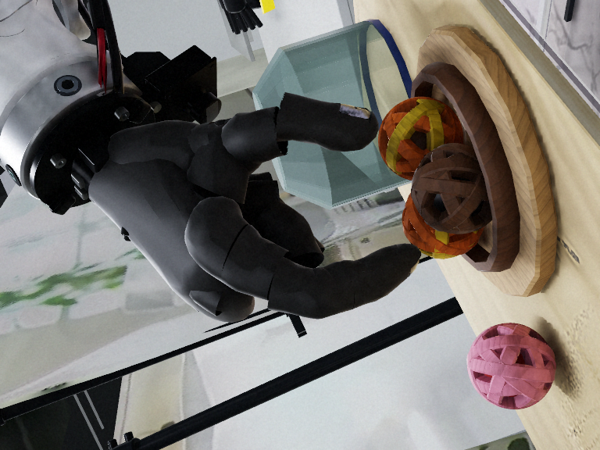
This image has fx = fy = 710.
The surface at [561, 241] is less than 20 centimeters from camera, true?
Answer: No.
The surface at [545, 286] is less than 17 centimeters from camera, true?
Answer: No.
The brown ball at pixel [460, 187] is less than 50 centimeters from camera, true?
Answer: Yes.
